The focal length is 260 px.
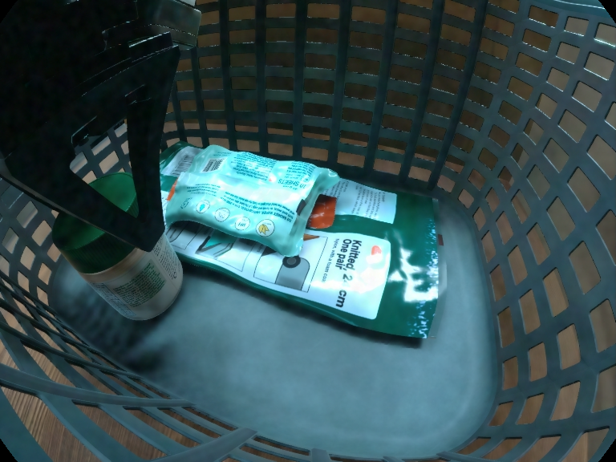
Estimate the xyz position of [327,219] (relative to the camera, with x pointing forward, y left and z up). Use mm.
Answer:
(202, -16, 9)

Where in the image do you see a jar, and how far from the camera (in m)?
(143, 289), 0.130 m

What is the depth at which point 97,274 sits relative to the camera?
0.104 m

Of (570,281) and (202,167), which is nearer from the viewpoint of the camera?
(570,281)

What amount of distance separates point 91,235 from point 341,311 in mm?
147

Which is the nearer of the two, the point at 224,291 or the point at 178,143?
the point at 224,291

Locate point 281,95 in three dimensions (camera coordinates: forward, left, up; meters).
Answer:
(0.209, 0.024, 0.122)

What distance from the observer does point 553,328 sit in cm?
8.2

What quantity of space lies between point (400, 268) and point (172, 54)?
173 millimetres

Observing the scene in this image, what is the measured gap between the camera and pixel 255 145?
0.361 m

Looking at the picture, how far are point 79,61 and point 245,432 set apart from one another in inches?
6.03

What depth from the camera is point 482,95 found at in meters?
0.270

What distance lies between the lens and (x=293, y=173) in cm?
19.2

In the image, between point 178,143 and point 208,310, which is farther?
point 178,143

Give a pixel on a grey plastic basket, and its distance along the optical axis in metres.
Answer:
[330,374], 0.136 metres

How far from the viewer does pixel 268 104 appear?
37.5 centimetres

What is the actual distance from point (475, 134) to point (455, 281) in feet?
0.419

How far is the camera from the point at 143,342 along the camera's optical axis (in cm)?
13.9

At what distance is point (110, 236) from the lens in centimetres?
9.9
